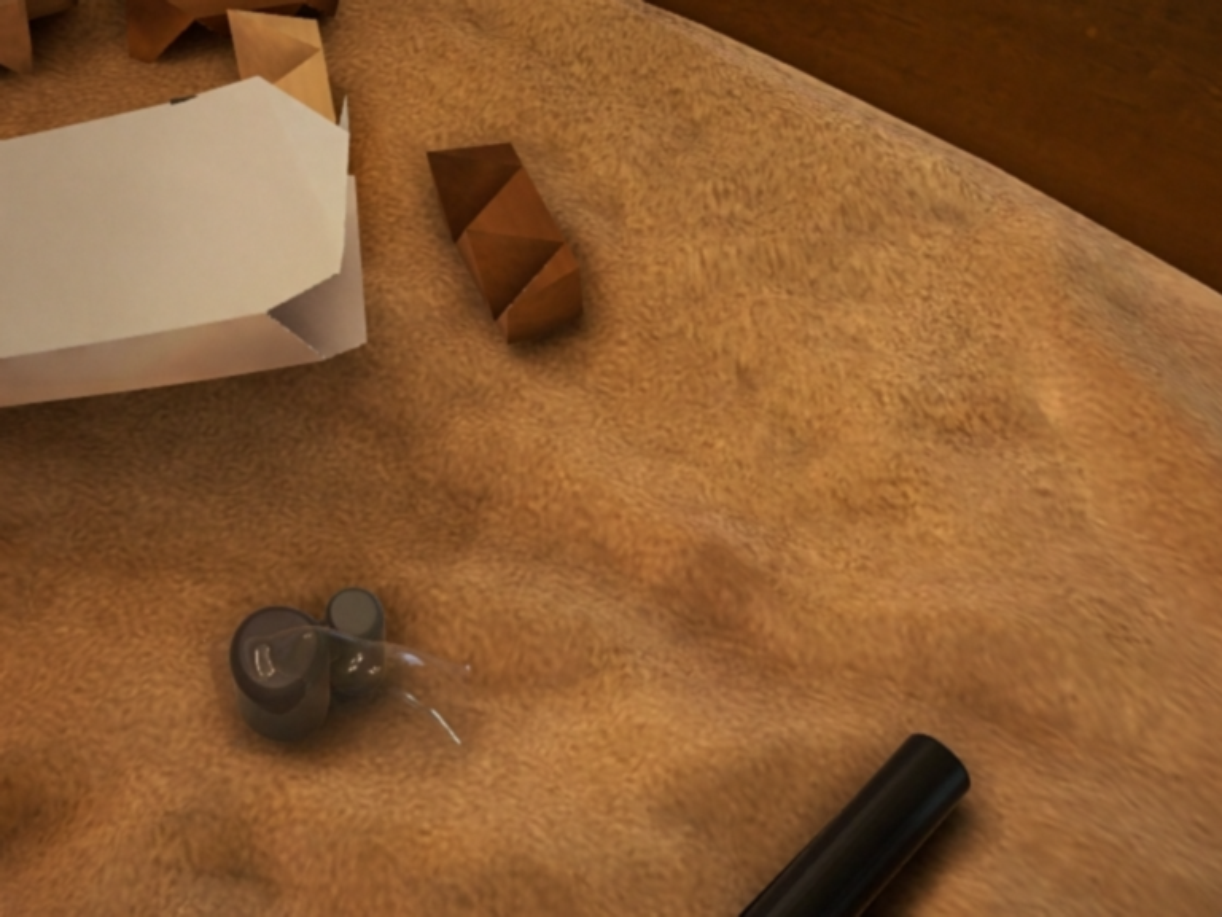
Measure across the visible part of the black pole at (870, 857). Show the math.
True size ≈ 1.7 cm
Endpoints: (830, 820), (892, 878)
Size in the image = sqrt((892 - 830)^2 + (878 - 820)^2) = 85 px
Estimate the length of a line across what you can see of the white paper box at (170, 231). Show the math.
True size ≈ 6.2 cm
Endpoints: (154, 107), (190, 382)
Size in the image = sqrt((190 - 154)^2 + (382 - 107)^2) = 277 px
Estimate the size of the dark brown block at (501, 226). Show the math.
True size ≈ 5.4 cm
Endpoints: (461, 148), (554, 329)
Size in the image = sqrt((554 - 461)^2 + (329 - 148)^2) = 203 px
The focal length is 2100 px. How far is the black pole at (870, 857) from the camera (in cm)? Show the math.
Depth = focal length * true size / size in the image = 2100 * 1.7 / 85 = 42.0 cm
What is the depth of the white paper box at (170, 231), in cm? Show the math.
Depth = focal length * true size / size in the image = 2100 * 6.2 / 277 = 47.0 cm
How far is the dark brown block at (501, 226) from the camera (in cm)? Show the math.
Depth = focal length * true size / size in the image = 2100 * 5.4 / 203 = 55.9 cm
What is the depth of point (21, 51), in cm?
57.3
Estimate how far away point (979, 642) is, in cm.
46.3
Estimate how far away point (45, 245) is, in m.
0.458
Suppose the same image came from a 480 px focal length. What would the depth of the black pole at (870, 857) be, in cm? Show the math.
Depth = focal length * true size / size in the image = 480 * 1.7 / 85 = 9.6 cm
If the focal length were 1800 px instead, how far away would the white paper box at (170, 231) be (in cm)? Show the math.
Depth = focal length * true size / size in the image = 1800 * 6.2 / 277 = 40.3 cm
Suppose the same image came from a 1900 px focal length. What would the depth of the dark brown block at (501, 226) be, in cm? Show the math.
Depth = focal length * true size / size in the image = 1900 * 5.4 / 203 = 50.5 cm
